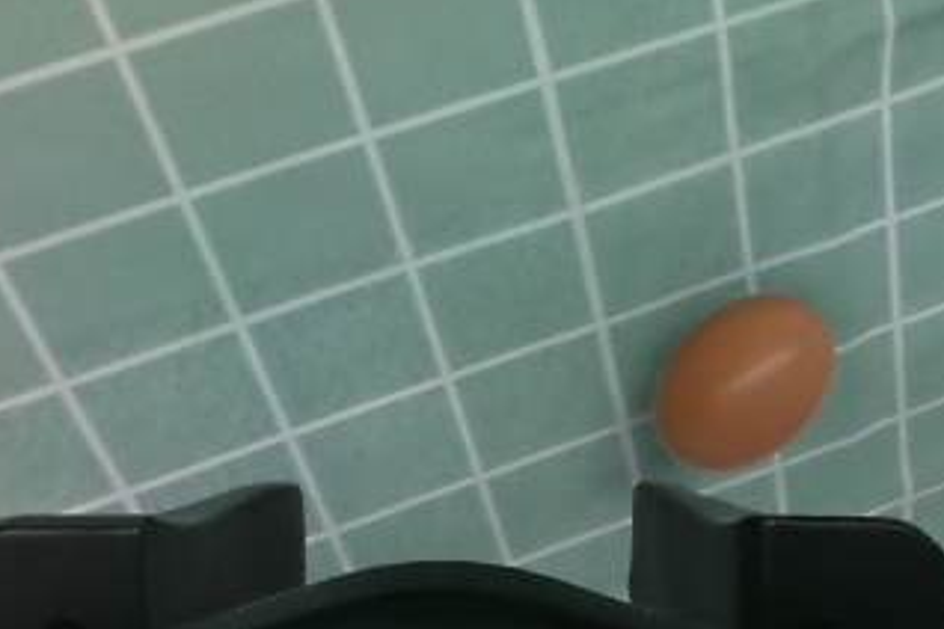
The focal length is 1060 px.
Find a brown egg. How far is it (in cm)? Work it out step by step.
Pixel: (749, 366)
Edges: (671, 456), (816, 311)
Size in pixels = √((816 − 671)² + (456 − 311)²) = 205 px
Actual size ≈ 5.7 cm
Depth = focal length × actual size / size in pixels = 1060 × 5.7 / 205 = 29.5 cm
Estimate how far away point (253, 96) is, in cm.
25.3
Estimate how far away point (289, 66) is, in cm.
25.2
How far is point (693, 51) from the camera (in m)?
0.274
